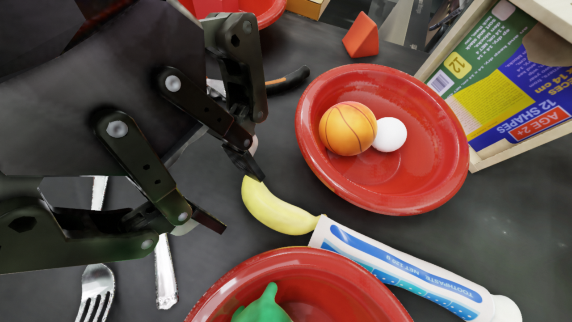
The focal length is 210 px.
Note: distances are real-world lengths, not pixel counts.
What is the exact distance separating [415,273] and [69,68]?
238 mm

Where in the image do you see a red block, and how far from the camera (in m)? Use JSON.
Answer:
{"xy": [366, 44], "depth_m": 0.311}

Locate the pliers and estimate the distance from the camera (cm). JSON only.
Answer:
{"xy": [270, 86], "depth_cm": 26.9}

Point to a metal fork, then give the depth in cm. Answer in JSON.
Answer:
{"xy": [95, 276], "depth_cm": 17.9}

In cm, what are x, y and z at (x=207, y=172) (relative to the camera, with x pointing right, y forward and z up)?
(-8.6, 23.1, -1.3)

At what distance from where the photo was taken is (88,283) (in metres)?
0.18

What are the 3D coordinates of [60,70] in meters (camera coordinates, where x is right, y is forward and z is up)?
(-0.065, 0.061, 0.026)

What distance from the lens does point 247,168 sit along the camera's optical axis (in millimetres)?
152

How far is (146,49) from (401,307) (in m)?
0.20

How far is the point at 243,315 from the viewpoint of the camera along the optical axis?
13.7cm

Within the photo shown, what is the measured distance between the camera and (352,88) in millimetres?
254

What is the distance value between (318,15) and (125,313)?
44.9cm

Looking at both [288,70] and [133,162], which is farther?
[288,70]

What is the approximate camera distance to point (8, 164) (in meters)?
0.06

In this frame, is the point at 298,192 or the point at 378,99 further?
the point at 378,99

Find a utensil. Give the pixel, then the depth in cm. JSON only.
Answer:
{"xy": [169, 283], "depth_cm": 18.3}

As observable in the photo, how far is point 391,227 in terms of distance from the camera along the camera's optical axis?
0.725 ft

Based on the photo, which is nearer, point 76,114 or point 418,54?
point 76,114

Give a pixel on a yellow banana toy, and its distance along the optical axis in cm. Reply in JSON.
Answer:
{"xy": [265, 205], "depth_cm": 18.9}

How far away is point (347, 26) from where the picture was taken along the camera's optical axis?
1.55 m

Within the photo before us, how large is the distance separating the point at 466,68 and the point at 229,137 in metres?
0.28

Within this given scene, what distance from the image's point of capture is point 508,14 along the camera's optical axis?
19.2cm

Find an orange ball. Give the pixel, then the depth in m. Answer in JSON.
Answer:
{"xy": [338, 136], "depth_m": 0.207}
